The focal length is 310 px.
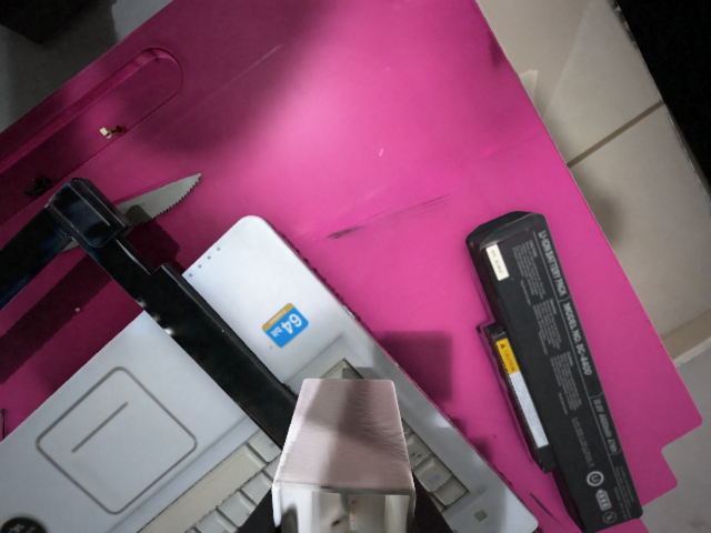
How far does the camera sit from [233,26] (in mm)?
174

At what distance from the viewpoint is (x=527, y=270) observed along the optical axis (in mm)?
176

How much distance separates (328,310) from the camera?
16.4cm

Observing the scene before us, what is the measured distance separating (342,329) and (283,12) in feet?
0.590

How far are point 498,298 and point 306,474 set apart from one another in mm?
147

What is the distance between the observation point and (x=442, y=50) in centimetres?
17.8

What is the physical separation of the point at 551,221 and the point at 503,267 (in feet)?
0.169

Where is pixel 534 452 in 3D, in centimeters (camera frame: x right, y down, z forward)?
(11.8, 12.3, 20.3)

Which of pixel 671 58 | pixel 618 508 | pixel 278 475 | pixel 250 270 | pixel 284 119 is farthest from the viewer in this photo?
pixel 671 58

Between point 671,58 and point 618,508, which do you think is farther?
point 671,58

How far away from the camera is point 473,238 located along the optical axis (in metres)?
0.187

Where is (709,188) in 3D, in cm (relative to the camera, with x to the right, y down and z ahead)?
(73.8, -16.3, 64.2)

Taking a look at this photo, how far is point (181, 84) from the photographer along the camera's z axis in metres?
0.183

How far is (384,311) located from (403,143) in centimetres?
10.5

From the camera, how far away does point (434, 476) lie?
178 millimetres

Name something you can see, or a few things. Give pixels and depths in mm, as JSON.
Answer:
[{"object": "silver serrated knife", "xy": [149, 203], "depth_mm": 186}, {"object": "black battery pack", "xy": [563, 420], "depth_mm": 194}]

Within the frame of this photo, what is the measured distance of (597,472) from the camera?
0.199 meters

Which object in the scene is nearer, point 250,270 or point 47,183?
point 250,270
